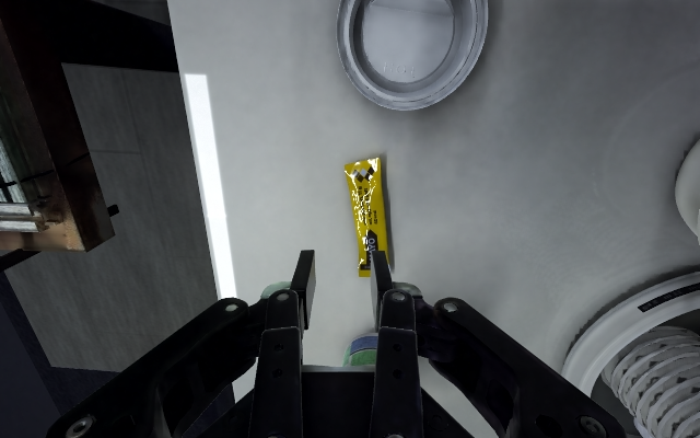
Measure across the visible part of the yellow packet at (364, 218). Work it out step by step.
True size ≈ 2.6 cm
Edge pixels: (354, 220), (384, 215)
Apparent size = √((384 − 354)² + (220 − 215)²) = 30 px
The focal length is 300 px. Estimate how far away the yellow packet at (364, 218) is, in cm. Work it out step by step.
Distance = focal length × true size / apparent size = 300 × 2.6 / 30 = 26.0 cm
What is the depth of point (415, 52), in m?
0.205
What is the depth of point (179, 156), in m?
1.134
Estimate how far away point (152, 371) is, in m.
0.085
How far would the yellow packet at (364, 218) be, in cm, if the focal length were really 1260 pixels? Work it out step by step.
Distance = focal length × true size / apparent size = 1260 × 2.6 / 30 = 109.2 cm
